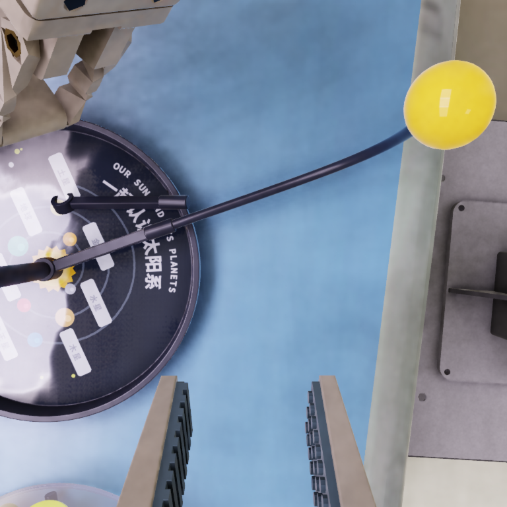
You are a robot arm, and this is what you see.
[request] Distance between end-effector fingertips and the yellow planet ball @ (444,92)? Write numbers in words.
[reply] ninety-two millimetres
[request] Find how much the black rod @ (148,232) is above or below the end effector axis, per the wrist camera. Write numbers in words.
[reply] fourteen millimetres up
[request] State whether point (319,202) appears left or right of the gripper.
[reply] right
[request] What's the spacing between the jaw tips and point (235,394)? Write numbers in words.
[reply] eighty-five millimetres
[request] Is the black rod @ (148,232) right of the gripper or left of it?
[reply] left
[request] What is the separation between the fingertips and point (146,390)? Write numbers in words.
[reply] ninety-five millimetres
